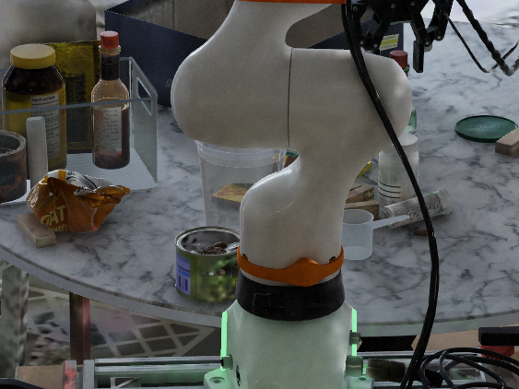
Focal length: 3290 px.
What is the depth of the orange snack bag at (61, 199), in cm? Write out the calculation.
Physical size ≈ 10.4 cm
Edge pixels: (29, 192), (111, 212)
Size in pixels = √((111 - 29)² + (212 - 192)²) = 84 px
Distance = focal length × physical size / size in pixels = 3290 × 10.4 / 84 = 407.3 cm
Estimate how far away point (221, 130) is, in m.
3.476
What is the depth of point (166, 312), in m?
3.850
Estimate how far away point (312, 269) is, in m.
3.513
